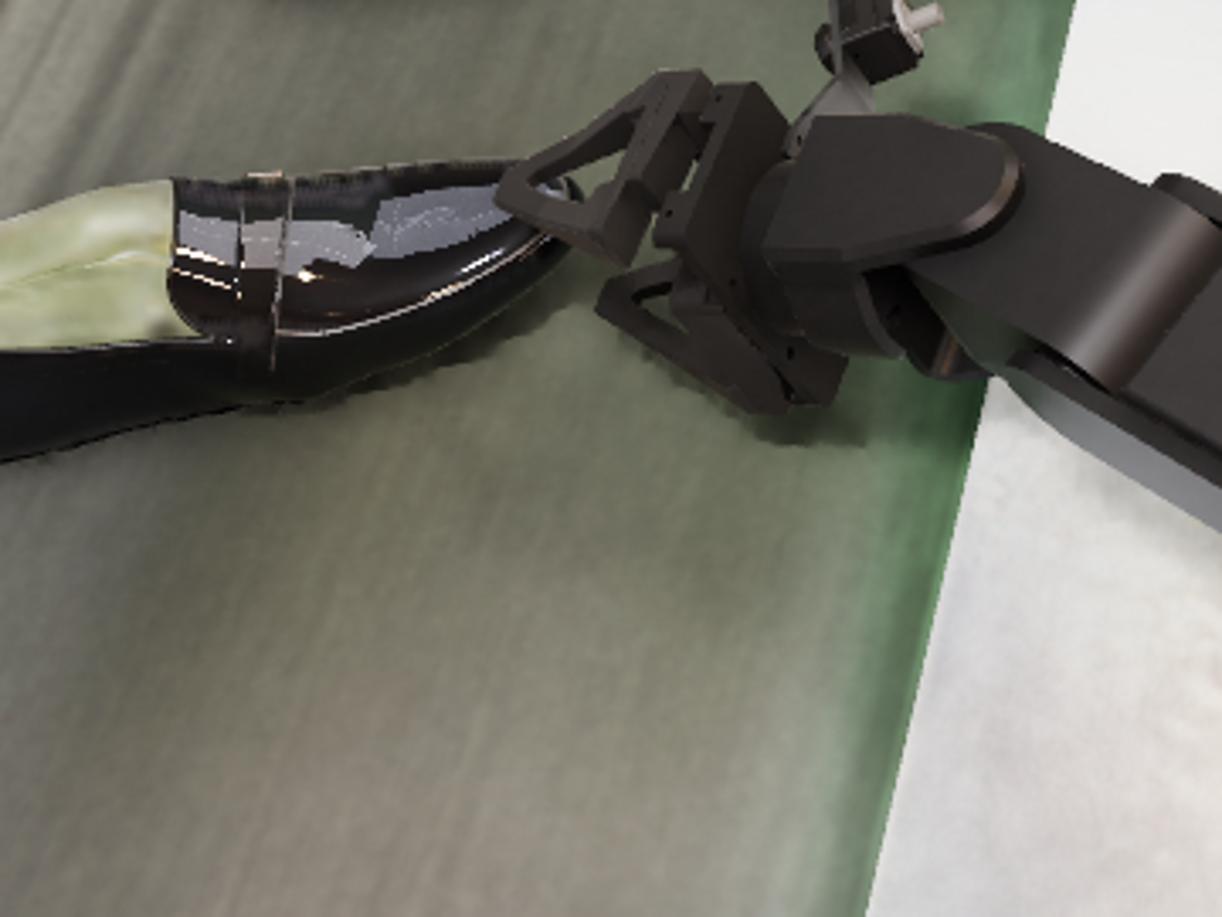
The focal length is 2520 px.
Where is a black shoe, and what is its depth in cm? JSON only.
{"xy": [364, 259], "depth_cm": 89.3}
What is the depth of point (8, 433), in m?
0.90
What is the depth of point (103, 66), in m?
1.04
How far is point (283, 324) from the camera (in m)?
0.88
